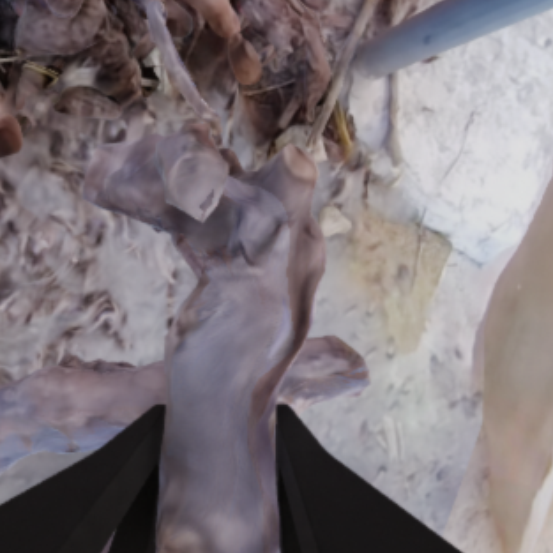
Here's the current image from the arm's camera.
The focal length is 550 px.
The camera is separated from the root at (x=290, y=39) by 0.595 m.
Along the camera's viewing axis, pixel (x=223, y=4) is 0.526 m out.
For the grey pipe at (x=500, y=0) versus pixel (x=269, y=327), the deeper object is the grey pipe at (x=500, y=0).
